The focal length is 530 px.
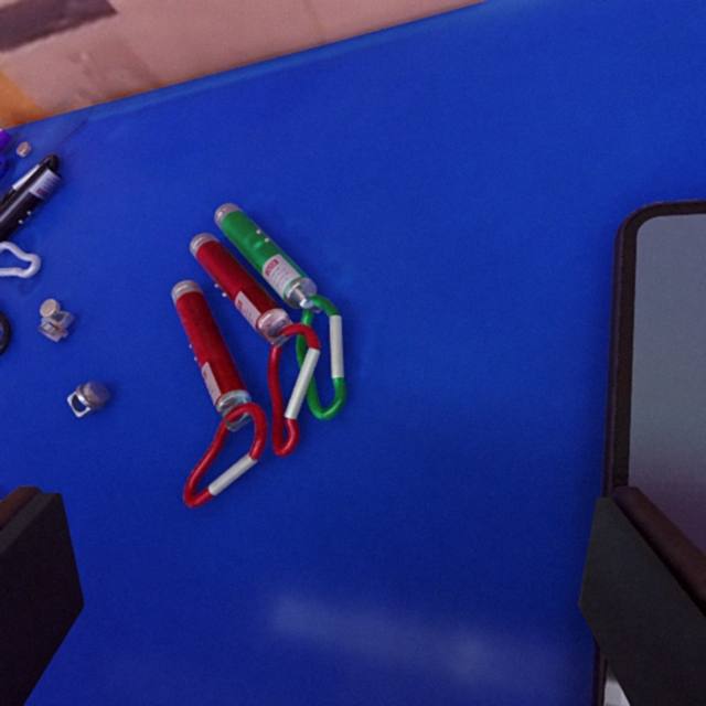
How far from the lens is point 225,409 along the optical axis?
0.188m

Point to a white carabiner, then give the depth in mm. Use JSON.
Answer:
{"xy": [25, 257], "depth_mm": 286}

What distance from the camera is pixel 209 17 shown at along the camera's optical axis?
0.859 ft

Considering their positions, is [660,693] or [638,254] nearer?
[660,693]

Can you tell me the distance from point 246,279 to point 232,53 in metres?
0.150

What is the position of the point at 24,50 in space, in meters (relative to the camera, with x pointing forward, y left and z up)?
(0.301, 0.187, 0.172)

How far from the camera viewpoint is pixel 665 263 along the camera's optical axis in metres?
0.150

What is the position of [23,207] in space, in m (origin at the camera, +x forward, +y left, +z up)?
(0.299, 0.187, 0.082)

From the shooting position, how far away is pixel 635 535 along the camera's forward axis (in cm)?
6.9

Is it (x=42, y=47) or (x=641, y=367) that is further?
(x=42, y=47)

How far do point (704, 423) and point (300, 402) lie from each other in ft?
0.381

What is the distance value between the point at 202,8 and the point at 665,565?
29.6cm

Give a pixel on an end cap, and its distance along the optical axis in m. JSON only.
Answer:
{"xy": [55, 328], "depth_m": 0.246}

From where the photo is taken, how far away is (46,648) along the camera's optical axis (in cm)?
7.4

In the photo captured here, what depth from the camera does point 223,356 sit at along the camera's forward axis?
0.196 meters

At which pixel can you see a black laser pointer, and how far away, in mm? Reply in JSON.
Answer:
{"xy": [18, 202], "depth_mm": 297}

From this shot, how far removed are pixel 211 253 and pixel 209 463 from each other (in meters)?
0.086

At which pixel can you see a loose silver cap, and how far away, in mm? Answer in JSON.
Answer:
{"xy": [96, 392], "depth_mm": 219}

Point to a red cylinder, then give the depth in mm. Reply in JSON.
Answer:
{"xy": [265, 308], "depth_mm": 194}

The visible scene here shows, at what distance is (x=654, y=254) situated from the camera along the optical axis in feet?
0.498

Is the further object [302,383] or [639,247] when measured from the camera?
[302,383]

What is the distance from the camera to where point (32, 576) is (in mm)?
71
